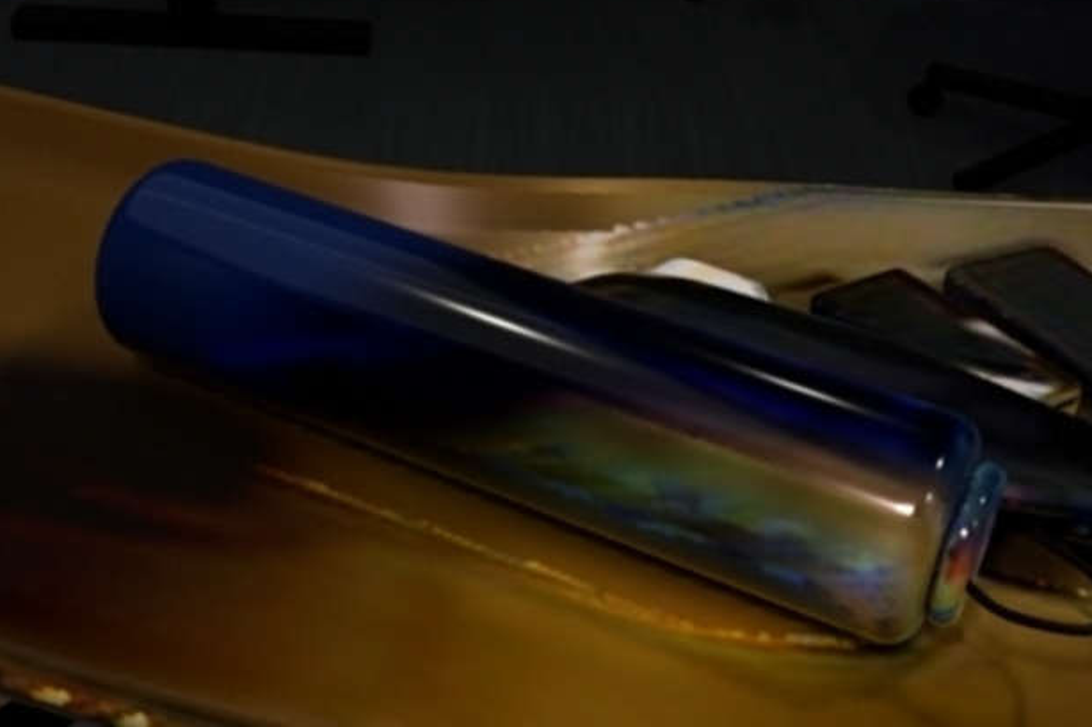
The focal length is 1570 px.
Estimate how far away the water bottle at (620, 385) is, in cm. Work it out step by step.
Physical span ≈ 8.7 cm
Edge pixels: (575, 524), (646, 309)
Span in pixels = √((646 - 575)² + (524 - 309)²) = 226 px
Depth = focal length × physical span / span in pixels = 1570 × 8.7 / 226 = 60.4 cm
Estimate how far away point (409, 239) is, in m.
0.64
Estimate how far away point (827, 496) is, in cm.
54.7
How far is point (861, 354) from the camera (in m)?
0.66
